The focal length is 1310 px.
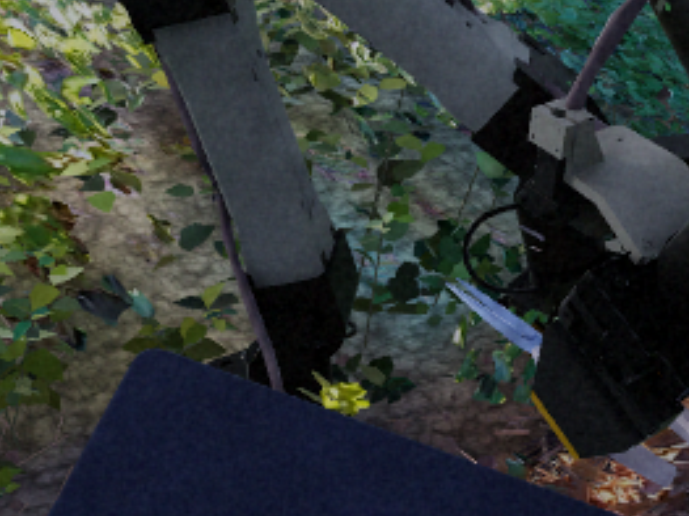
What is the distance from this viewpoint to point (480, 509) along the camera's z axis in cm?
57.5

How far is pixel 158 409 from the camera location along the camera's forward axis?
655 millimetres

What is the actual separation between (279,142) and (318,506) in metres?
0.340

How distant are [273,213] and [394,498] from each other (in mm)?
340

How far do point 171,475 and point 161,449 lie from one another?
0.067 ft

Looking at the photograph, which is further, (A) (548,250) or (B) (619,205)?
(A) (548,250)

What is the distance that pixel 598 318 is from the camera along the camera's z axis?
0.506m

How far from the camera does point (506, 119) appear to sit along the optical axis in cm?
81.6

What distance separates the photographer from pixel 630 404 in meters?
0.503

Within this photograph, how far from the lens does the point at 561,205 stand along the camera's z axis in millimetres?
534

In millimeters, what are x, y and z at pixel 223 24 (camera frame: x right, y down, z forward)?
(-72, -142, 817)

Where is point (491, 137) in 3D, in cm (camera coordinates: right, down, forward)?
(9.3, -7.6, 82.5)

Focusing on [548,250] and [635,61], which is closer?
[548,250]

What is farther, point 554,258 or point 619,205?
point 554,258

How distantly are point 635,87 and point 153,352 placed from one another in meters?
0.445

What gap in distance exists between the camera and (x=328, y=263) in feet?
3.001

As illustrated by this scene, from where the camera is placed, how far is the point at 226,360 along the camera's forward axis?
107.5 cm
